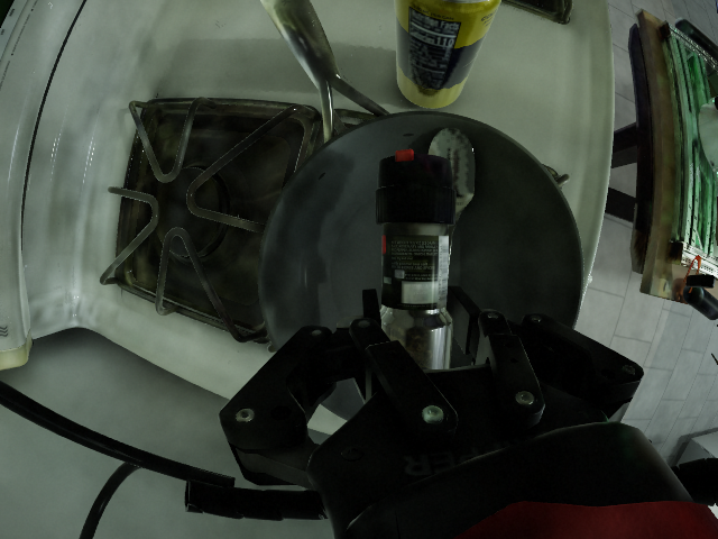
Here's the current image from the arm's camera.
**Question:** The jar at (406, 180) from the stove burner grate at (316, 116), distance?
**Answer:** About 15.2cm.

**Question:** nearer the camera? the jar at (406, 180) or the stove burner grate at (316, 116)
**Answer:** The jar sits closer.

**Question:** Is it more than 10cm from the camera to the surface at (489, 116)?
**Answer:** Yes.

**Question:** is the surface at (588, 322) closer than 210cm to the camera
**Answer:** Yes.

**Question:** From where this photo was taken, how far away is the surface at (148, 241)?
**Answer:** Its depth is about 31.1cm.

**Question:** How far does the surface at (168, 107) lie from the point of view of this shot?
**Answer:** That's 26.7cm.

